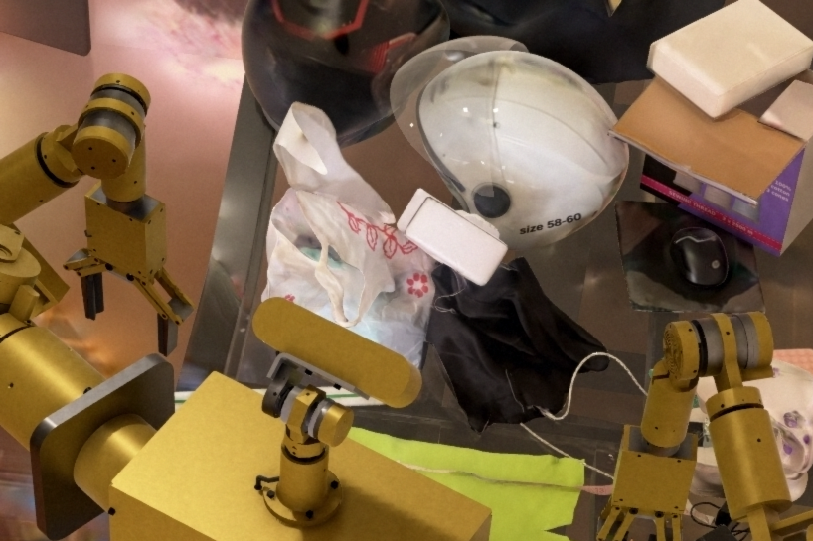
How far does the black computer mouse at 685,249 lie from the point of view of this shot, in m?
~3.43 m
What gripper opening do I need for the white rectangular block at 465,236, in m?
~0.06 m
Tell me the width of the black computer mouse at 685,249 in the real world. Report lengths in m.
~0.07 m
